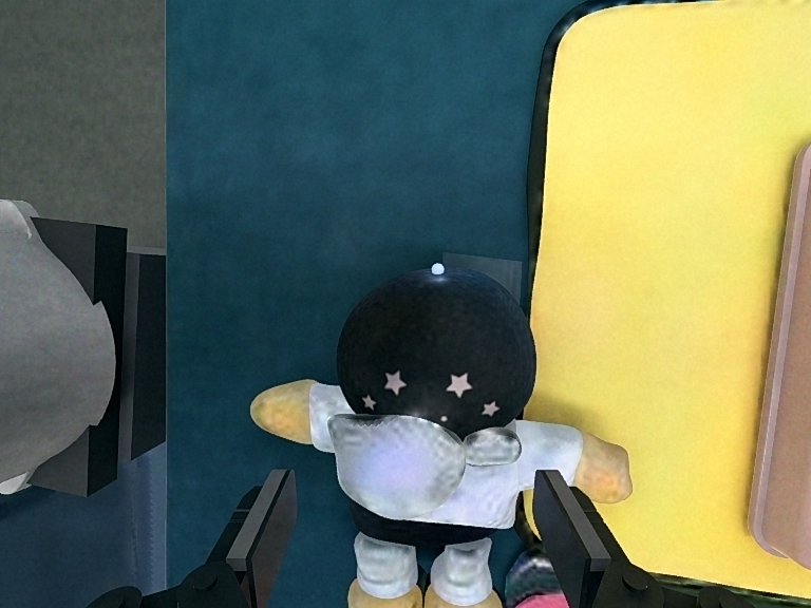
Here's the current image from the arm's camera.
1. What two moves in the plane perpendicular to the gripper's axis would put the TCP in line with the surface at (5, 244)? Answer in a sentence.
It's 8.8 inches left and 3.1 inches up.
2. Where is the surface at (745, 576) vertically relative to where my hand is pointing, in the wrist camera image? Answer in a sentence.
Jog 3.4 inches down.
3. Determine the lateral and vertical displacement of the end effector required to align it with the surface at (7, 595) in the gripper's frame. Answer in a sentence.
Move 13.1 inches left and 8.3 inches down.
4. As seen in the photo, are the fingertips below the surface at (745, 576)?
No.
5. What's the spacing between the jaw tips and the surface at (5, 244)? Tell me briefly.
roughly 10.0 inches
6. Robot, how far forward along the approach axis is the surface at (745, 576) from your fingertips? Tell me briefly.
Approximately 1.4 inches.
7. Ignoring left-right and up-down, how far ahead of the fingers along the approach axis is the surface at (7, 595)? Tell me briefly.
4.9 inches ahead.
